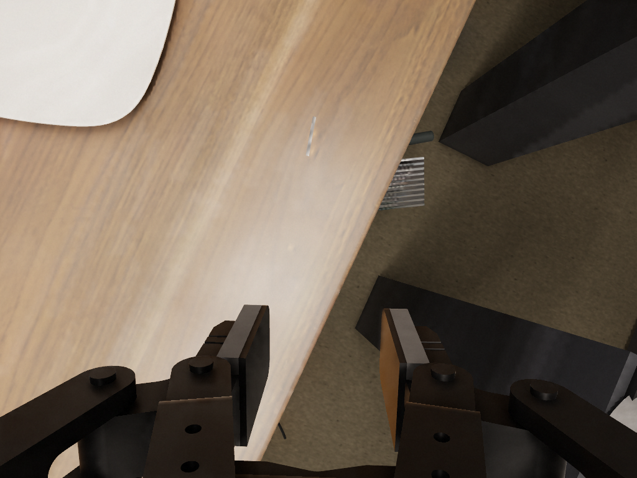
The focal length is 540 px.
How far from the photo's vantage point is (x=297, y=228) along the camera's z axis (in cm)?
39.6

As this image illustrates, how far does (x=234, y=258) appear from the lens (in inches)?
15.40

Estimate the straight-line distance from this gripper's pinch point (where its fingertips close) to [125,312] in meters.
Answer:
0.271

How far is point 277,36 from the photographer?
39.5cm

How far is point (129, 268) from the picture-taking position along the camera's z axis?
38.3cm

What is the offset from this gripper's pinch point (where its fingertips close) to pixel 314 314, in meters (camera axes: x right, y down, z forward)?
(-0.005, 0.025, 0.247)

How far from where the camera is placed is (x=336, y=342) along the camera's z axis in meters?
1.303

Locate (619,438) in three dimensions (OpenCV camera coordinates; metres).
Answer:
(0.050, 0.033, 0.090)

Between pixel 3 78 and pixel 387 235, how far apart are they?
1.032 metres

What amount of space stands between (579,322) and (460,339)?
80.3 centimetres

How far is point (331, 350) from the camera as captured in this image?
130.2 centimetres

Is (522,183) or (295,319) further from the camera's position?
(522,183)

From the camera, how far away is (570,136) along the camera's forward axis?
974mm

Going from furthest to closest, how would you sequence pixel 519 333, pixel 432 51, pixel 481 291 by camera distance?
pixel 481 291 → pixel 519 333 → pixel 432 51

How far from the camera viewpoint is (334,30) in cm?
40.0

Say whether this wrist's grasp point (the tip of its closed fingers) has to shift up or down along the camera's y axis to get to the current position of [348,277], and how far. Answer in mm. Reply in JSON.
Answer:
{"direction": "down", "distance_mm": 64}

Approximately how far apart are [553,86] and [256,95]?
61.2 cm

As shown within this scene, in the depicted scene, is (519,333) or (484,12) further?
(484,12)

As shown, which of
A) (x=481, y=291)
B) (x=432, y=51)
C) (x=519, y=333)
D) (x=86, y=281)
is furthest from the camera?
(x=481, y=291)

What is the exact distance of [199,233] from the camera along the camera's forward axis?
15.29 inches

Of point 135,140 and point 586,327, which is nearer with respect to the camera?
point 135,140

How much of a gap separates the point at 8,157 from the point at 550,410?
0.386 m

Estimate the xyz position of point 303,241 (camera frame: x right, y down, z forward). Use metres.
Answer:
(-0.011, 0.002, 0.397)

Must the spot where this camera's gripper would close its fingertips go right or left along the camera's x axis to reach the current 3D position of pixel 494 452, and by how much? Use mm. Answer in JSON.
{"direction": "right", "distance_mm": 32}

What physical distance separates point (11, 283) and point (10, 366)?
0.188ft

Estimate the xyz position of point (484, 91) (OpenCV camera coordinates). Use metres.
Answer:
(0.349, -0.309, 1.135)
